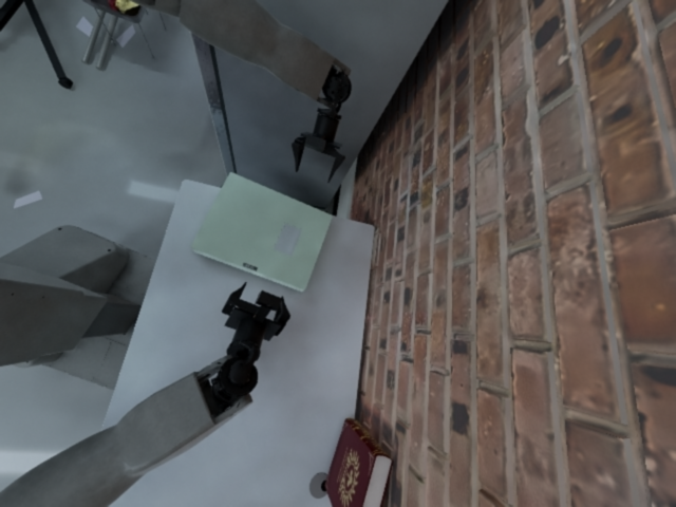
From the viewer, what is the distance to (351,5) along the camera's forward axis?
58.9 cm

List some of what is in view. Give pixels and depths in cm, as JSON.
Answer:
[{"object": "pale green box", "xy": [282, 236], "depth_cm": 74.7}, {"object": "dark red book", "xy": [370, 467], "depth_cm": 54.1}]

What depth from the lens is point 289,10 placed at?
1.989ft

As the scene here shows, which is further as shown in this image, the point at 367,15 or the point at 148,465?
the point at 367,15

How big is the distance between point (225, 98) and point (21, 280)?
703 millimetres

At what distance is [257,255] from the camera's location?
2.363 feet

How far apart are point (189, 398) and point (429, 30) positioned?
0.895 meters

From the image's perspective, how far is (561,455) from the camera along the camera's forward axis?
274mm

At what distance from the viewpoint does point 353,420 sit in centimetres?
72.2

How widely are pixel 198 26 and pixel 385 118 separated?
77.0 centimetres

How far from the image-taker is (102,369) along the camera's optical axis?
102.6 cm

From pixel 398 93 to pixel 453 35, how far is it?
32.2 cm

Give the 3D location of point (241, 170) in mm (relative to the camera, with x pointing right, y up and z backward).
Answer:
(-468, 401, -1295)

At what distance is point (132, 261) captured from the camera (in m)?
1.133

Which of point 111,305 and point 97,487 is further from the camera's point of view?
point 111,305

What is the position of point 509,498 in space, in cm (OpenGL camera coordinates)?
(20.0, -28.5, -31.2)

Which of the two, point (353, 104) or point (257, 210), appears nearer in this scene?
point (257, 210)

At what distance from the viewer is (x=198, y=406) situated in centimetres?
41.6
